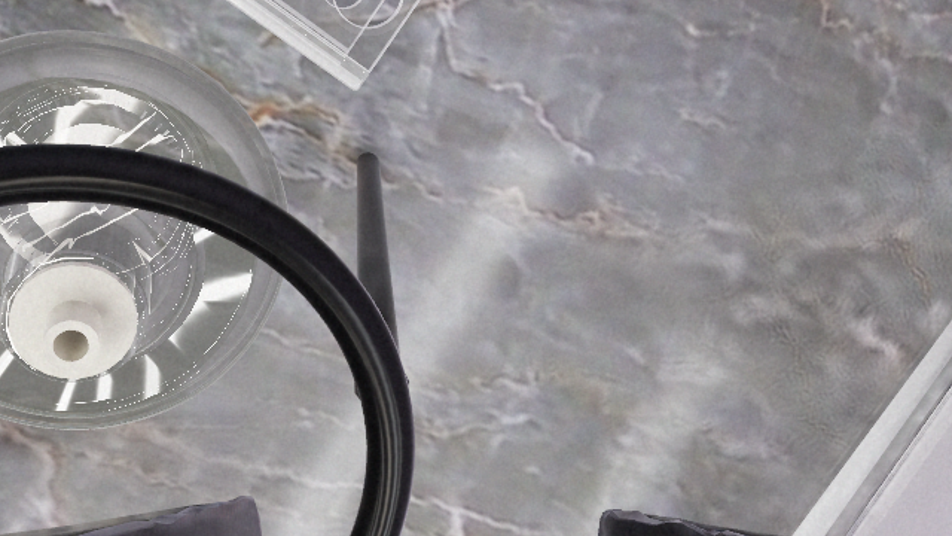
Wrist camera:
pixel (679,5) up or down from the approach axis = down
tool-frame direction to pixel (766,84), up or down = down
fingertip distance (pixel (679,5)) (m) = 0.203
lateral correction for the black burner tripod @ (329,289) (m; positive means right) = -0.012
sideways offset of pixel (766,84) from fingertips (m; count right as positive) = 0.087
